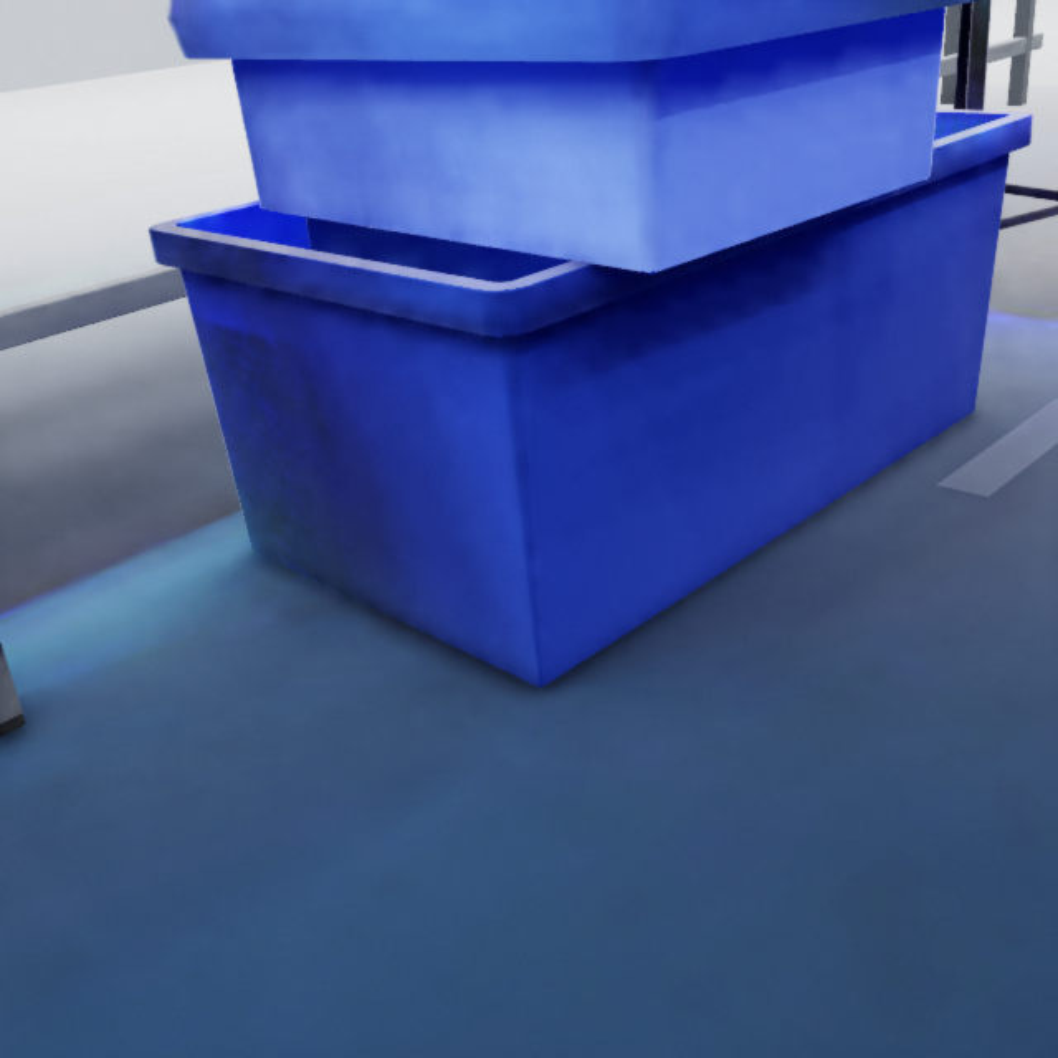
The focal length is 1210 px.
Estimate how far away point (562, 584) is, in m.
0.93
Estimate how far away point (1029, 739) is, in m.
0.84
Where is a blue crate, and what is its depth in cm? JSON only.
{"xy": [584, 519], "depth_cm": 92.1}
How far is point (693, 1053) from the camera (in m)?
0.63
